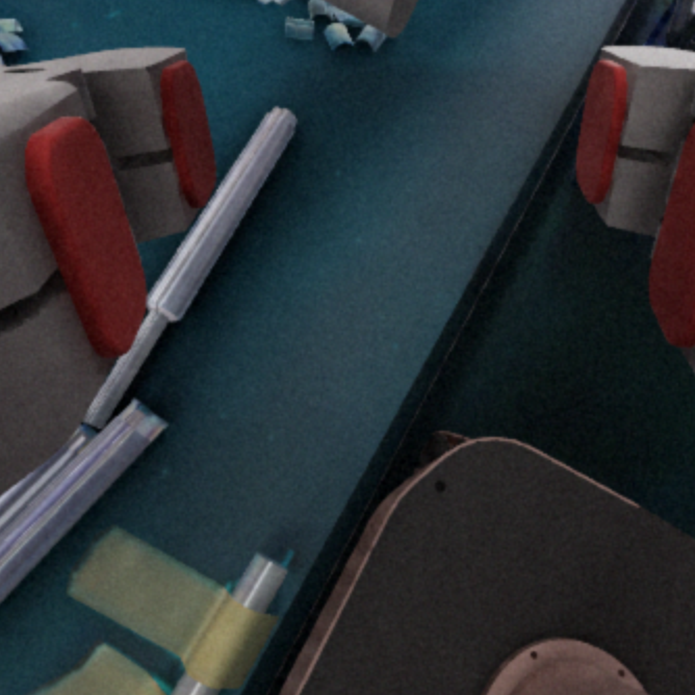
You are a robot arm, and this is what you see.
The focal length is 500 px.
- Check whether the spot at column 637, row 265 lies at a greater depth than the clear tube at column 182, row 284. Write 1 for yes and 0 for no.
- 1
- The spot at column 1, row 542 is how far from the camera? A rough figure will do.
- 15 cm.
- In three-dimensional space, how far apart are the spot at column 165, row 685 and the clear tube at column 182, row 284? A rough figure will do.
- Straight line: 11 cm.
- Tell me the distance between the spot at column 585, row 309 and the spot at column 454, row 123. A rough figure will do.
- approx 81 cm
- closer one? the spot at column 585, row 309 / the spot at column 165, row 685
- The spot at column 165, row 685 is closest.
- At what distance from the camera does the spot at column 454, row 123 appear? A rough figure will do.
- I'd estimate 21 cm.
